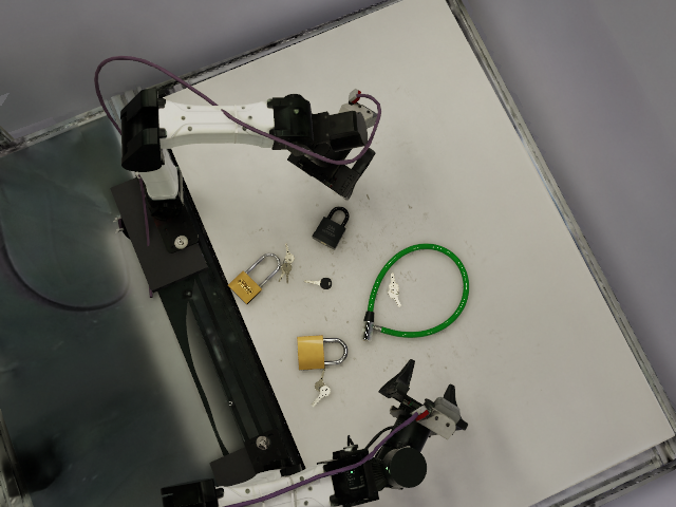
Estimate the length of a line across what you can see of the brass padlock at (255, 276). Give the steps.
Physical size ≈ 11.8 cm
Endpoints: (236, 295), (278, 256)
Size in the image = √((278 − 236)² + (295 − 256)²) = 57 px
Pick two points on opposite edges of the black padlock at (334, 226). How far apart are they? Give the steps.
Physical size ≈ 5.6 cm
Endpoints: (322, 219), (345, 232)
Size in the image = √((345 − 322)² + (232 − 219)²) = 26 px
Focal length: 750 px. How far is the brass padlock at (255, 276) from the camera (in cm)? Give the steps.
Depth = focal length × physical size ÷ size in the image = 750 × 11.8 ÷ 57 = 155.3 cm
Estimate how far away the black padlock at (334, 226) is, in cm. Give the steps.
Depth = focal length × physical size ÷ size in the image = 750 × 5.6 ÷ 26 = 161.5 cm
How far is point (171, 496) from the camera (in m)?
1.117
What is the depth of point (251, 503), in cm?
107.8
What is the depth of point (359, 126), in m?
1.245
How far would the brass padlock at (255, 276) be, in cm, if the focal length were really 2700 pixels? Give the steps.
Depth = focal length × physical size ÷ size in the image = 2700 × 11.8 ÷ 57 = 558.9 cm
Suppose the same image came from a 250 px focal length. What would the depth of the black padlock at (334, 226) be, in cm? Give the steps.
Depth = focal length × physical size ÷ size in the image = 250 × 5.6 ÷ 26 = 53.8 cm
